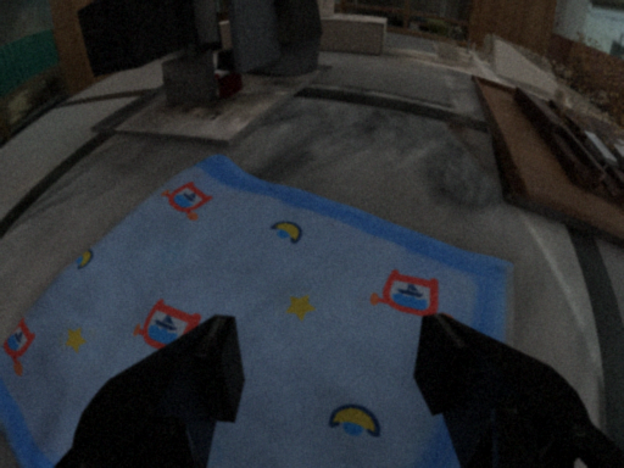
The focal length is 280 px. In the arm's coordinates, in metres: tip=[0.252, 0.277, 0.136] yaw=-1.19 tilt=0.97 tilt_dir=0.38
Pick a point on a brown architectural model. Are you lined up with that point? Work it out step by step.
Brown architectural model: at (568, 174)
Spot straight below the gripper: (326, 374)
Gap right in the image ≈ 0.293 m
Gap up in the image ≈ 0.172 m
Image right, in the arm's axes = (cos(yaw), sin(yaw)) = (cos(-1.19), sin(-1.19)) = (0.372, -0.928)
Image up, in the arm's axes = (-sin(yaw), cos(yaw)) = (0.928, 0.372)
Move = gap right × image right + gap up × image up = 0.293 × (0.372, -0.928) + 0.172 × (0.928, 0.372) = (0.269, -0.208) m
Goal = tip + move = (0.252, 0.277) + (0.269, -0.208) = (0.521, 0.069) m
Length of the move = √(0.269² + (-0.208)²) = 0.340 m
Lined up (within 0.02 m)? 0.340 ≥ 0.02, so no
